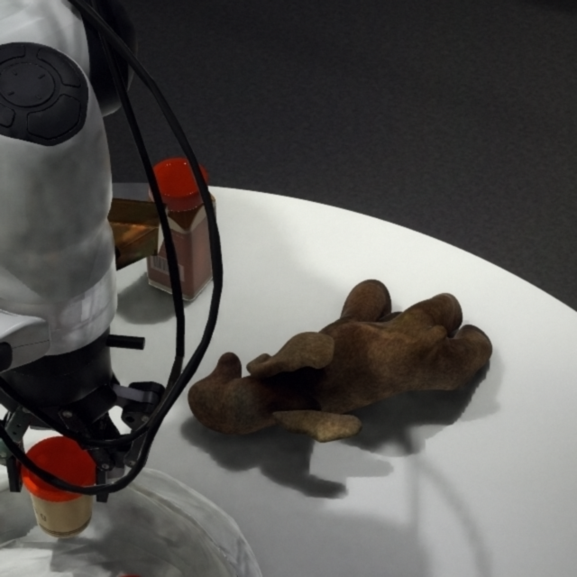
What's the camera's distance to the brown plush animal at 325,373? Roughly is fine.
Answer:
Estimated at 5 ft.
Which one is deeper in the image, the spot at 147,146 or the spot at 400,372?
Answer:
Probably the spot at 147,146.
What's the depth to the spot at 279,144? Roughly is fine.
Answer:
Approximately 9 ft.
